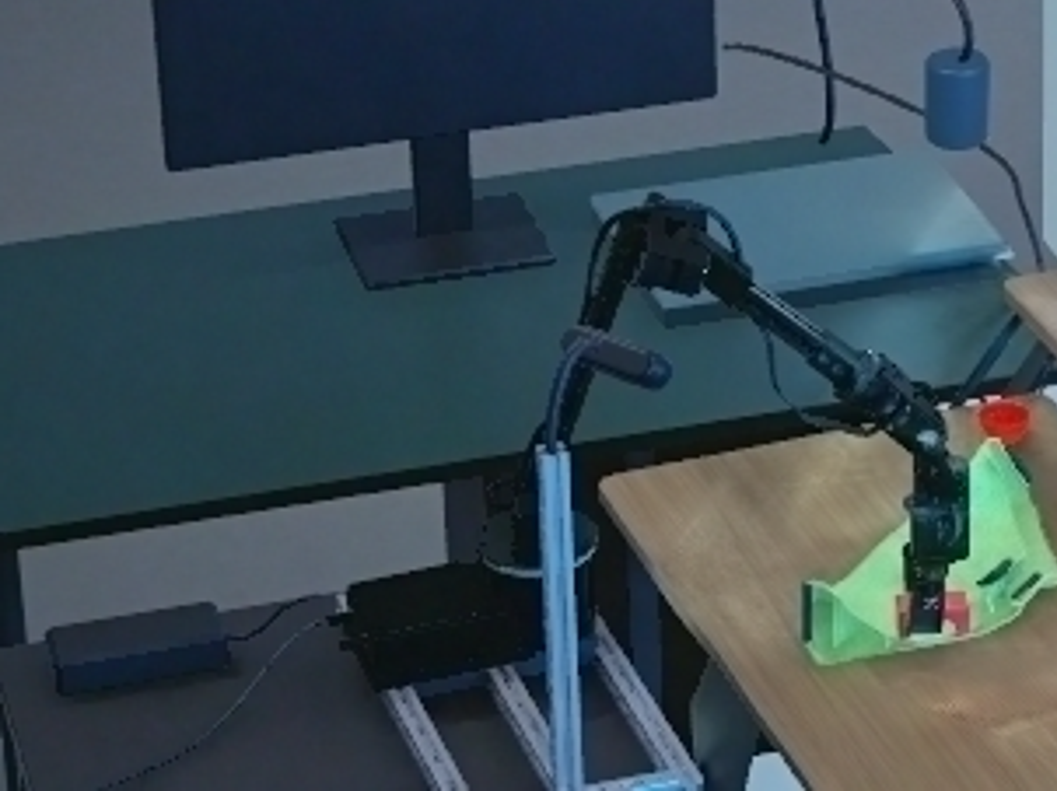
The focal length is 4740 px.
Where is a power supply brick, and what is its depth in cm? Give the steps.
Location: (159, 631)
Edge pixels: (49, 663), (227, 633)
Apparent size = sqrt((227 - 49)**2 + (663 - 633)**2) = 181 px
Real size ~ 14.2 cm
Depth = focal length * real size / apparent size = 4740 * 14.2 / 181 = 371.9 cm
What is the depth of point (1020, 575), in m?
4.025
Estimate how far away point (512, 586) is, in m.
3.806
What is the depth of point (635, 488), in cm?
415.9
